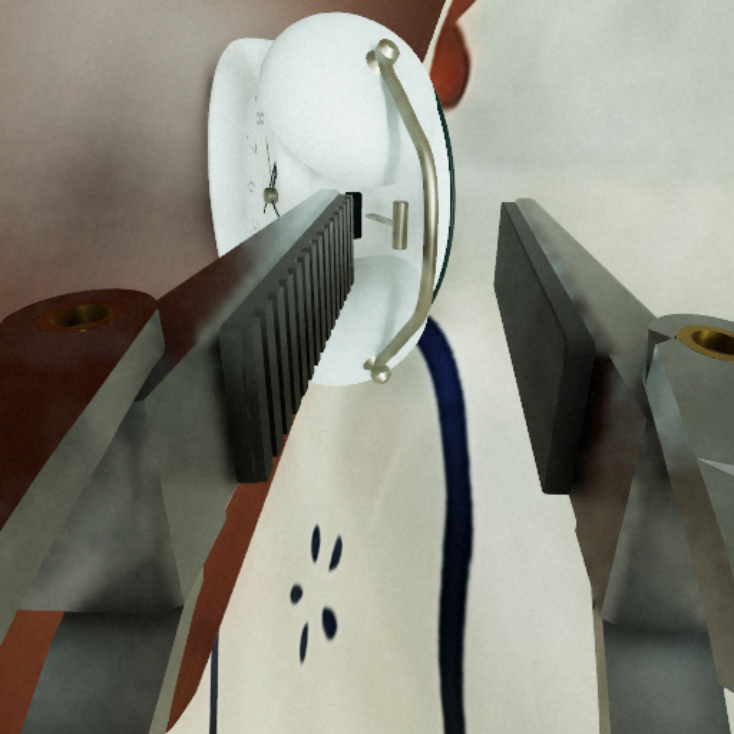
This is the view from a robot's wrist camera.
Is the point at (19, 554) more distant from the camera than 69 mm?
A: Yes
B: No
B: No
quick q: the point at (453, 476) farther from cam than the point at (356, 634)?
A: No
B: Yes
A: No
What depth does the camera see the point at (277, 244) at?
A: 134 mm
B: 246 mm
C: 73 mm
C: 73 mm
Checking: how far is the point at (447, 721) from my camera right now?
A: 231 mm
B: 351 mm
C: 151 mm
C: 151 mm
